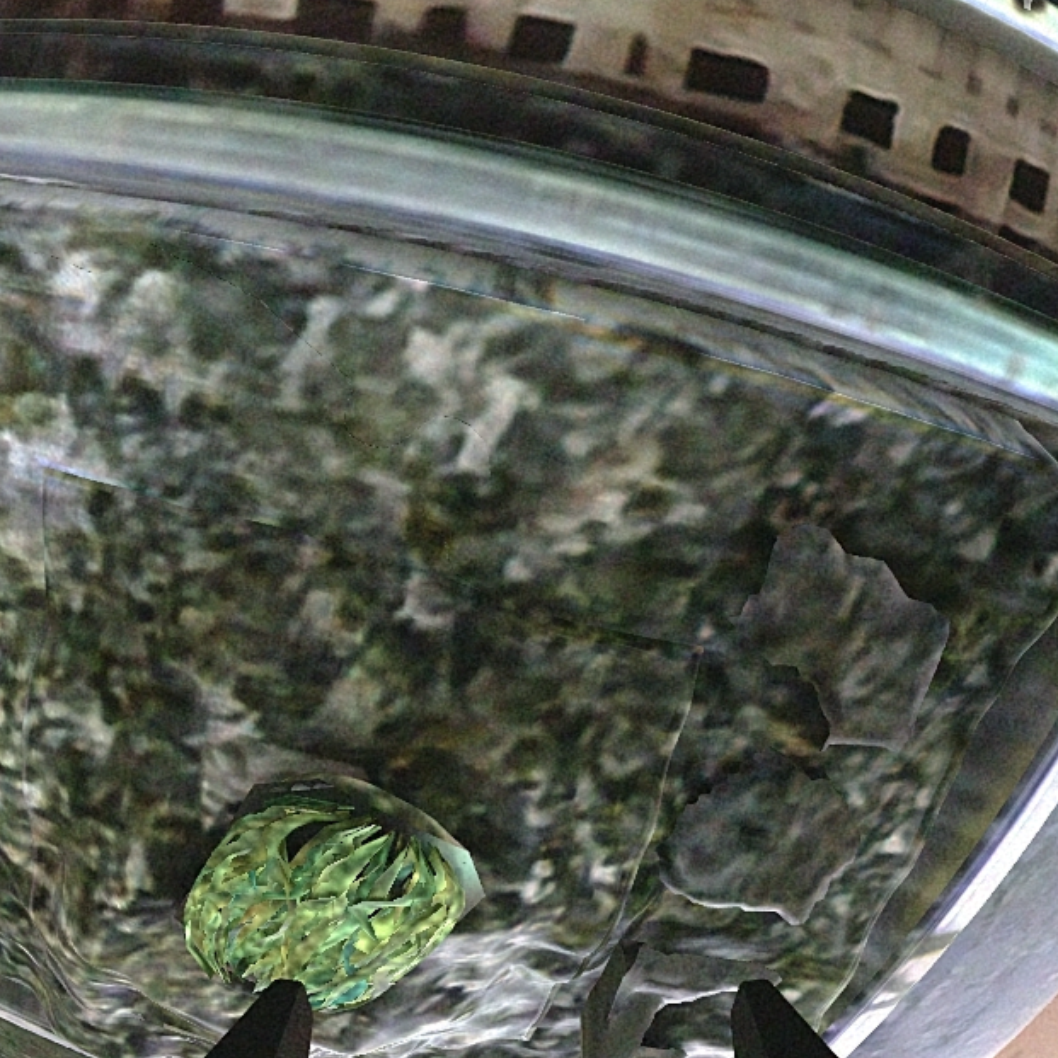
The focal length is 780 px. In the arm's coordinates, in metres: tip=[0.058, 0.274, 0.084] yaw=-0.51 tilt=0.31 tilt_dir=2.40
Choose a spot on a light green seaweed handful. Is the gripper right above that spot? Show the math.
Light green seaweed handful: at (304, 851)
Spot straight below the gripper: (609, 791)
Gap right in the picture ≈ -0.047 m
Gap up in the picture ≈ 0.002 m
Picture right, in the arm's axes = (cos(yaw), sin(yaw)) = (cos(-0.51), sin(-0.51)) = (0.873, -0.488)
Picture up, in the arm's axes = (-sin(yaw), cos(yaw)) = (0.488, 0.873)
Move = gap right × picture right + gap up × picture up = -0.047 × (0.873, -0.488) + 0.002 × (0.488, 0.873) = (-0.040, 0.025) m
Goal = tip + move = (0.058, 0.274) + (-0.040, 0.025) = (0.018, 0.299) m
Distance to move = √((-0.040)² + 0.025²) = 0.047 m
Lined up (within 0.02 m)? 0.047 ≥ 0.02, so no
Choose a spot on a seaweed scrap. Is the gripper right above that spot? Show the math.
Seaweed scrap: at (794, 810)
Spot straight below the gripper: (609, 791)
Gap right in the picture ≈ 0.038 m
Gap up in the picture ≈ -0.003 m
Picture right, in the arm's axes = (cos(yaw), sin(yaw)) = (cos(-0.51), sin(-0.51)) = (0.873, -0.488)
Picture up, in the arm's axes = (-sin(yaw), cos(yaw)) = (0.488, 0.873)
Move = gap right × picture right + gap up × picture up = 0.038 × (0.873, -0.488) + (-0.003) × (0.488, 0.873) = (0.032, -0.021) m
Goal = tip + move = (0.058, 0.274) + (0.032, -0.021) = (0.090, 0.253) m
Distance to move = √(0.032² + (-0.021)²) = 0.038 m
Lined up (within 0.02 m)? 0.038 ≥ 0.02, so no
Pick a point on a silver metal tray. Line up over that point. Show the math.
Silver metal tray: at (38, 133)
Spot straight below the gripper: (609, 791)
Gap right in the picture ≈ -0.082 m
Gap up in the picture ≈ 0.127 m
Picture right, in the arm's axes = (cos(yaw), sin(yaw)) = (cos(-0.51), sin(-0.51)) = (0.873, -0.488)
Picture up, in the arm's axes = (-sin(yaw), cos(yaw)) = (0.488, 0.873)
Move = gap right × picture right + gap up × picture up = -0.082 × (0.873, -0.488) + 0.127 × (0.488, 0.873) = (-0.010, 0.151) m
Goal = tip + move = (0.058, 0.274) + (-0.010, 0.151) = (0.048, 0.425) m
Distance to move = √((-0.010)² + 0.151²) = 0.151 m
Lined up already (within 0.02 m)? 0.151 ≥ 0.02, so no
